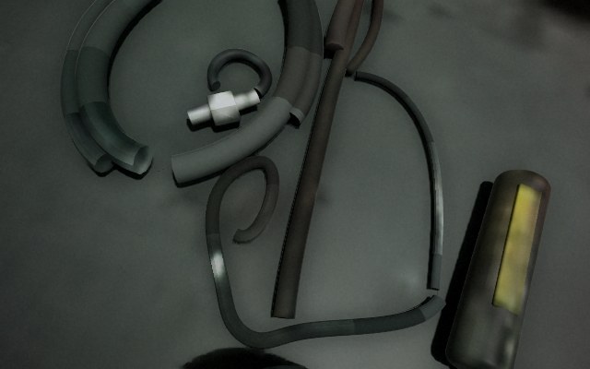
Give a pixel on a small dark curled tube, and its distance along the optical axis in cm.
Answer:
(217, 63), 19.3 cm

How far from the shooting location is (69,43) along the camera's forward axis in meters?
0.185

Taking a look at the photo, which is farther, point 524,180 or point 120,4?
point 120,4

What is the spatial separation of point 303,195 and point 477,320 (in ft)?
0.268

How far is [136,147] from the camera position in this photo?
15.9cm

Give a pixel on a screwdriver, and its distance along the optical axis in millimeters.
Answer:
(501, 232), 152 millimeters

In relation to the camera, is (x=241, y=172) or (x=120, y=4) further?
(x=120, y=4)

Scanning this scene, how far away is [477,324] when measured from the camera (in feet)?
0.448

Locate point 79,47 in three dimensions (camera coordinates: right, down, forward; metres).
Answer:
(-0.106, -0.067, 0.184)

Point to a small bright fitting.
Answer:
[227,103]

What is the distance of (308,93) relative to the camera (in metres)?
0.185

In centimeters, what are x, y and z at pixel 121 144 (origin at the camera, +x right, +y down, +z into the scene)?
(-7.4, -1.7, 15.9)

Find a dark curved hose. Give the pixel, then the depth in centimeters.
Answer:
(84, 44), 18.2 centimeters

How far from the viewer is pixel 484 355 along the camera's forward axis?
130 millimetres

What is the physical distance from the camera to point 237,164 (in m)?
0.170

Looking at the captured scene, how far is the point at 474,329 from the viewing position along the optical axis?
0.136 meters

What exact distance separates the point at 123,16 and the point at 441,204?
0.605 ft

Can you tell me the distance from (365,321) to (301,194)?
0.190 ft

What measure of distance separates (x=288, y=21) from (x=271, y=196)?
0.336ft

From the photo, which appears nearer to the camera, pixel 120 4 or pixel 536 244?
pixel 536 244

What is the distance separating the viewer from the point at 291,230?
6.21 inches
